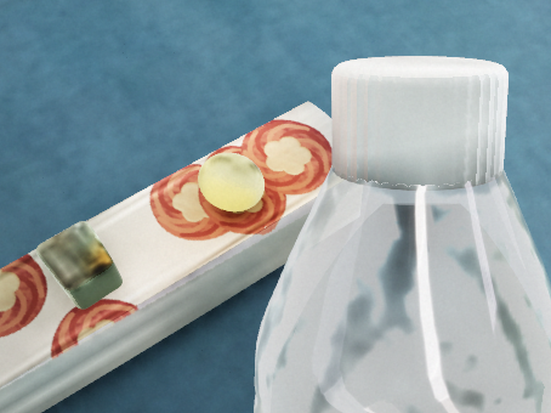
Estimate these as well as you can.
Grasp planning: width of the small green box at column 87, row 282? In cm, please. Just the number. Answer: 2.0
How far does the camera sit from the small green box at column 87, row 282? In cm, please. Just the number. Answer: 27.5
